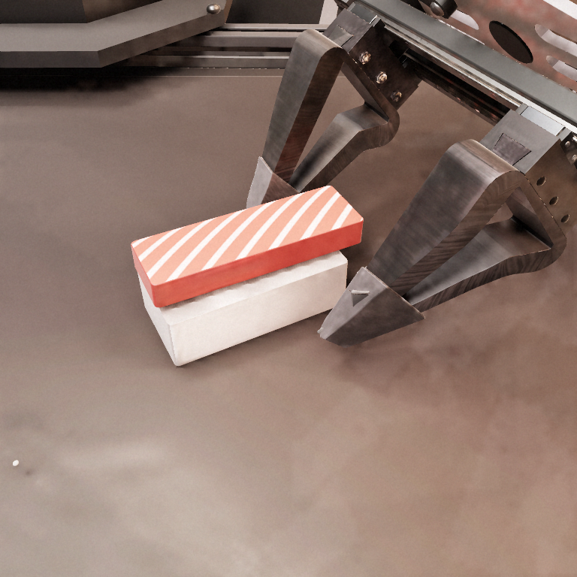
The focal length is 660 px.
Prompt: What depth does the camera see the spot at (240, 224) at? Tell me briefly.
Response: Estimated at 23.1 cm.

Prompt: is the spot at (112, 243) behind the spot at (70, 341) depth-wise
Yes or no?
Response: Yes

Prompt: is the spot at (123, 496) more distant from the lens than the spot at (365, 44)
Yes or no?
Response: No

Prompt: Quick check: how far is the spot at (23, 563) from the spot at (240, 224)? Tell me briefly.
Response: They're about 12.3 cm apart.

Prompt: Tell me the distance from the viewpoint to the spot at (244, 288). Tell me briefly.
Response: The depth is 22.5 cm.

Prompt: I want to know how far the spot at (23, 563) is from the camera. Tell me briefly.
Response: About 17.7 cm from the camera.

